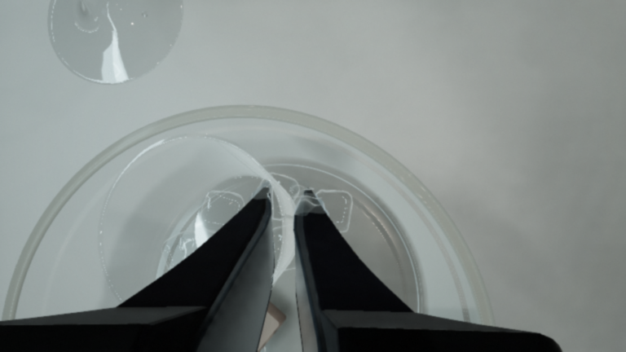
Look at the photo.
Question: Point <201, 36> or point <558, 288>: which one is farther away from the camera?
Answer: Point <201, 36>, by depth.

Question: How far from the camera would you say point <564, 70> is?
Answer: 189mm, roughly.

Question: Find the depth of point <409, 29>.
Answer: Around 198mm.

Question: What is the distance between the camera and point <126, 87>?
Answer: I'd say 212mm.

